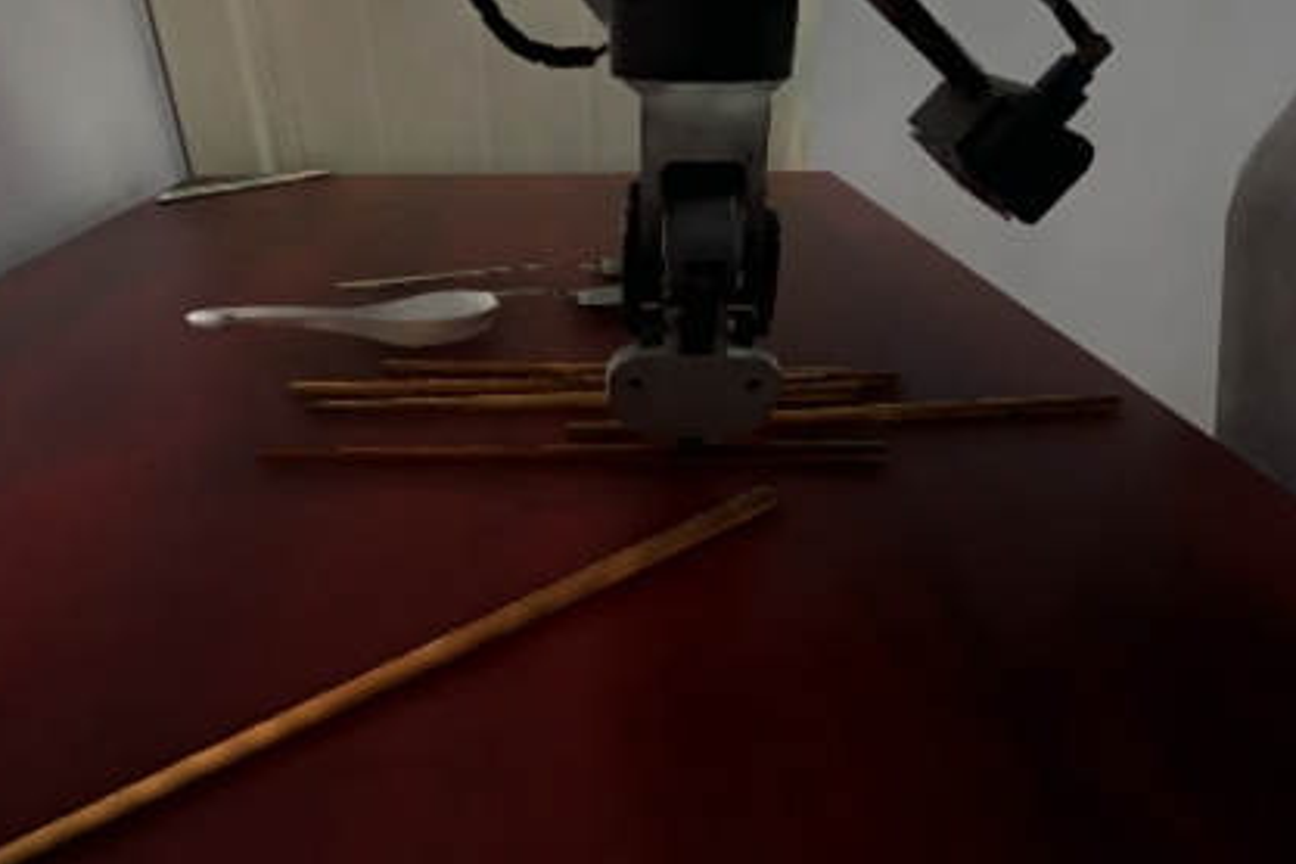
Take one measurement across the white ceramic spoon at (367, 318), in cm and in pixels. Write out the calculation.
True size ≈ 14.0 cm
Edges: (190, 318), (494, 318)
Size in pixels = 494 - 190 = 304 px
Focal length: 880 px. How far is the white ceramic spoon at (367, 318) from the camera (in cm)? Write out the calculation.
Distance = focal length * true size / size in pixels = 880 * 14.0 / 304 = 40.5 cm
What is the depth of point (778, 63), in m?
0.26
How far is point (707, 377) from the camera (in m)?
0.29
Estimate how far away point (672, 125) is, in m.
0.25
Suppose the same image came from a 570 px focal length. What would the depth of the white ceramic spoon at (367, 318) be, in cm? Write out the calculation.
Distance = focal length * true size / size in pixels = 570 * 14.0 / 304 = 26.2 cm
